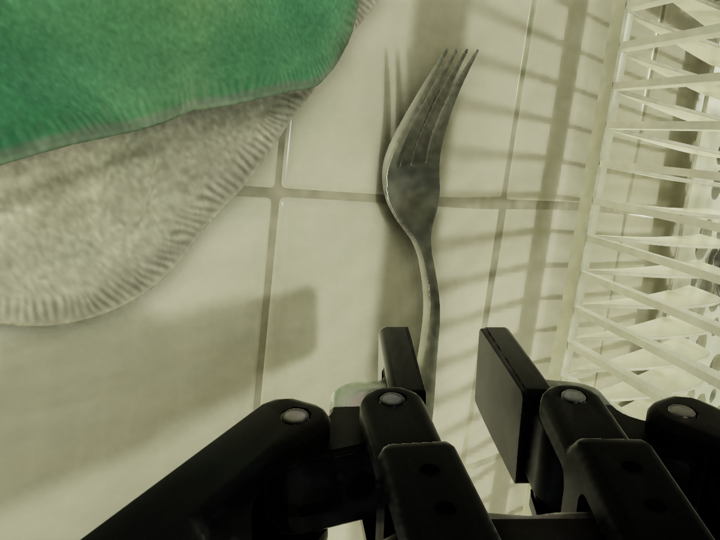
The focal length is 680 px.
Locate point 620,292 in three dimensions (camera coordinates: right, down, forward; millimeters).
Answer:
(95, 8, 250)

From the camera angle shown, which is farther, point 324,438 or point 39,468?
point 39,468

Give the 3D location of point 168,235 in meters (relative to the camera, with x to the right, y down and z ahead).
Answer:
(-0.044, -0.008, 0.156)

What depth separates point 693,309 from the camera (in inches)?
15.88

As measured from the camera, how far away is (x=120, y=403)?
168mm

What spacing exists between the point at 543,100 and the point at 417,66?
0.077 metres

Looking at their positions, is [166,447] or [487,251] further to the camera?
[487,251]

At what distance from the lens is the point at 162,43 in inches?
5.53

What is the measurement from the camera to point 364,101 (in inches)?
8.01

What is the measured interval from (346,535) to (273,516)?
0.129m

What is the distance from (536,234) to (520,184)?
0.091 feet

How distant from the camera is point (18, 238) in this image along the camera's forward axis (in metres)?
0.138

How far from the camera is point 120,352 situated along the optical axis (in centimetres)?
16.5

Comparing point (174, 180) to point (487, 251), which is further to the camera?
point (487, 251)

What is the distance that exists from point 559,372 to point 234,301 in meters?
0.156

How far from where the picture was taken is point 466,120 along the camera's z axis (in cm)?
23.9

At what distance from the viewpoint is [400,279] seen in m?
0.232
